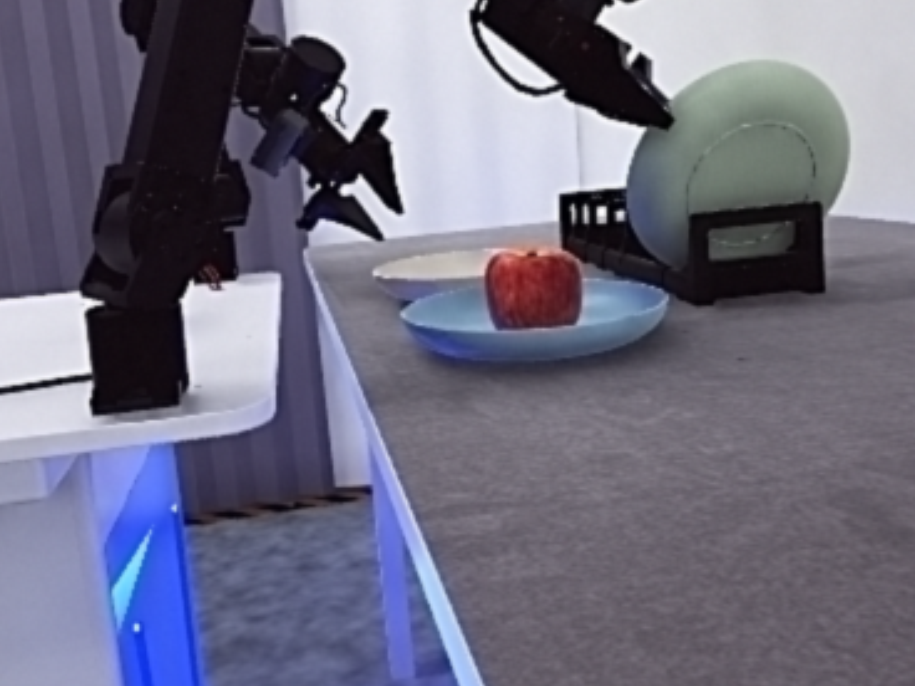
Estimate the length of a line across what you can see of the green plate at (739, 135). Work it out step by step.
True size: about 18.7 cm
Edge pixels: (627, 195), (845, 116)
Size in pixels = sqrt((845 - 627)^2 + (195 - 116)^2) = 232 px
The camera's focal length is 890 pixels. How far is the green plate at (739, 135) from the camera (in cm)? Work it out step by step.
Distance = focal length * true size / size in pixels = 890 * 18.7 / 232 = 71.7 cm
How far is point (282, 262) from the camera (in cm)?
224.7
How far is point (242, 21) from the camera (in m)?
0.591
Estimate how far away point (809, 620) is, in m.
0.274
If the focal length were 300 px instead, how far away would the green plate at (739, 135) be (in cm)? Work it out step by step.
Distance = focal length * true size / size in pixels = 300 * 18.7 / 232 = 24.2 cm
